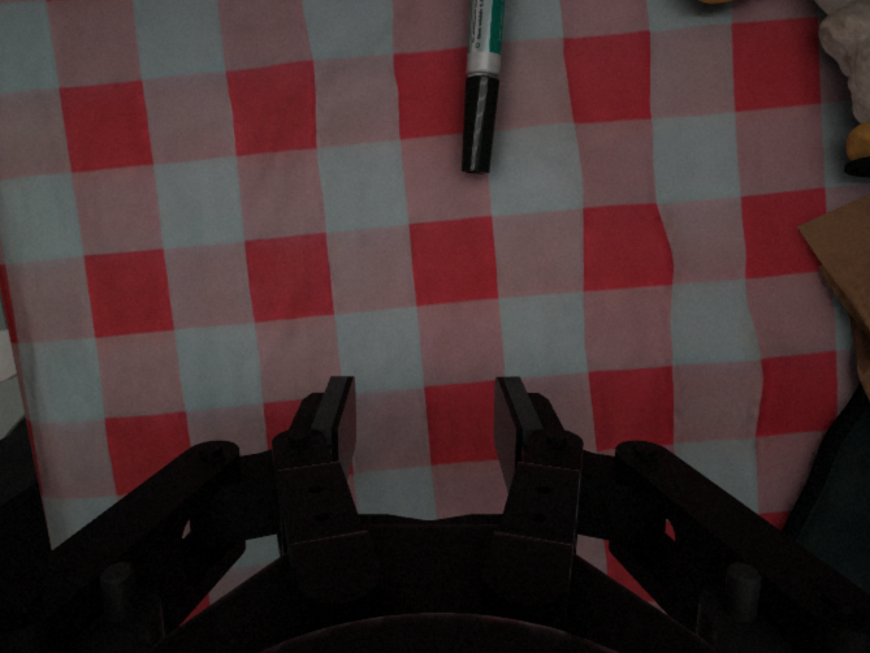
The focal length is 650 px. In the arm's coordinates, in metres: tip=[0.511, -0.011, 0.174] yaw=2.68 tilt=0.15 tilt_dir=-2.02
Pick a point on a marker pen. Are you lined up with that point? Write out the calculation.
Marker pen: at (489, 44)
Spot straight below the gripper: (423, 334)
Offset right in the image ≈ 0.030 m
Offset up in the image ≈ 0.137 m
Image right, in the arm's axes = (cos(yaw), sin(yaw)) = (cos(2.68), sin(2.68)) = (-0.895, 0.445)
Image up, in the arm's axes = (-sin(yaw), cos(yaw)) = (-0.445, -0.895)
Move = offset right × image right + offset up × image up = 0.030 × (-0.895, 0.445) + 0.137 × (-0.445, -0.895) = (-0.088, -0.109) m
Goal = tip + move = (0.511, -0.011) + (-0.088, -0.109) = (0.423, -0.120) m
Distance to move = √((-0.088)² + (-0.109)²) = 0.140 m
Lined up (within 0.02 m)? 0.140 ≥ 0.02, so no
